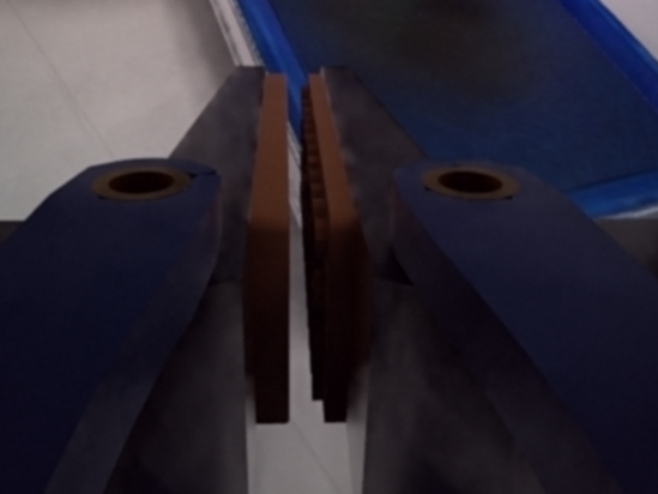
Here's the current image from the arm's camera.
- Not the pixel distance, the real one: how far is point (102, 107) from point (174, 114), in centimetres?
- ~1.7 cm
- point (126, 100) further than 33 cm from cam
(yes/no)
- No.
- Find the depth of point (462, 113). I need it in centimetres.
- Roughly 14.0 cm.
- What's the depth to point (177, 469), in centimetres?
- Looks like 4.6 cm.
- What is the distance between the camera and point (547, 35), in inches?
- The depth is 6.2 in.
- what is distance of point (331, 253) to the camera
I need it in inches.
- It's about 2.1 in away.
